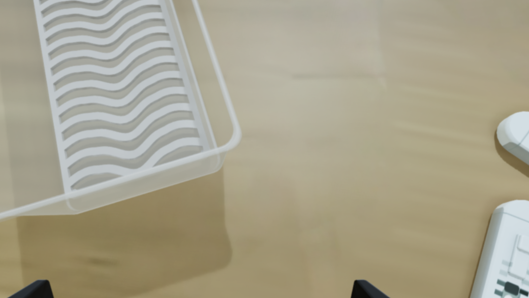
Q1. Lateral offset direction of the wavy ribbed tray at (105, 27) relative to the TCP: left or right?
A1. To reach the wavy ribbed tray at (105, 27), the hand has to go left.

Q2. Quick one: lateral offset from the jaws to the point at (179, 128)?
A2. The lateral offset of the point at (179, 128) from the gripper fingertips is 1.9 cm to the left.

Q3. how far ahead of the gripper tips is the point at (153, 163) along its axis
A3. Ignoring sideways offset, the point at (153, 163) is ahead of the fingertips along the tool axis by 10.2 cm.

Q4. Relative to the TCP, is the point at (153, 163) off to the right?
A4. nope

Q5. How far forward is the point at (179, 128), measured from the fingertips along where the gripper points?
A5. Counting only the direction the gripper points, the point at (179, 128) is ahead of the jaw tips by 11.6 cm.

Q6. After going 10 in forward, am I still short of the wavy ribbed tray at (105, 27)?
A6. nope

